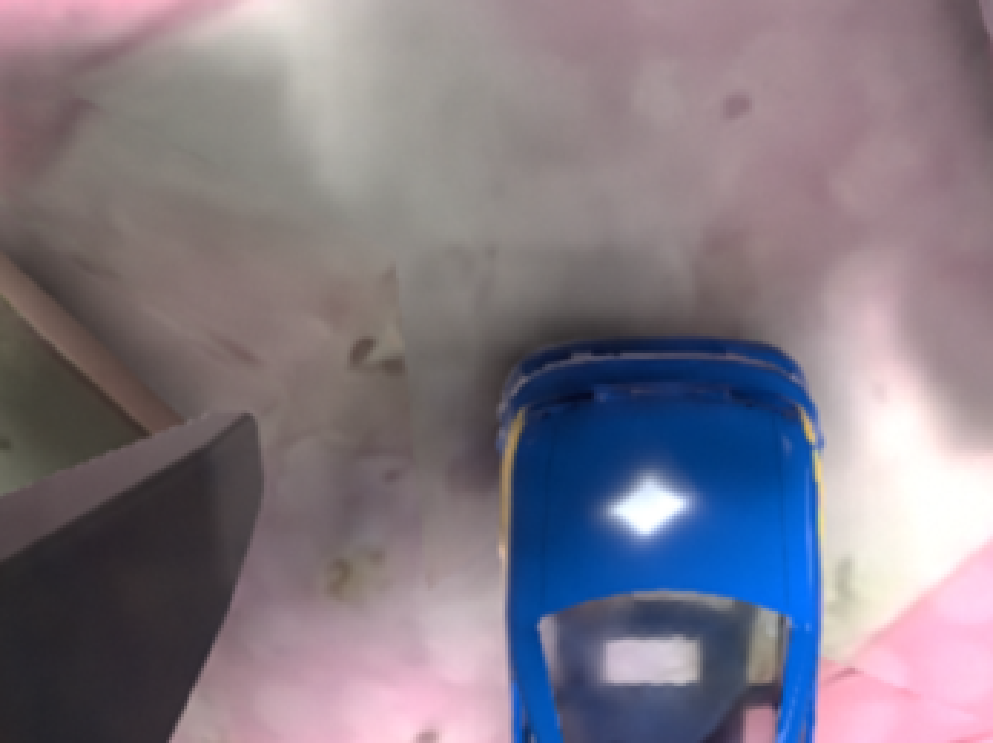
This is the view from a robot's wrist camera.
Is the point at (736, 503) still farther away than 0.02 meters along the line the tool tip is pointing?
Yep.
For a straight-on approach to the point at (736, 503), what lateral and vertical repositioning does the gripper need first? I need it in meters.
0.015 meters to the right, 0.024 meters down.
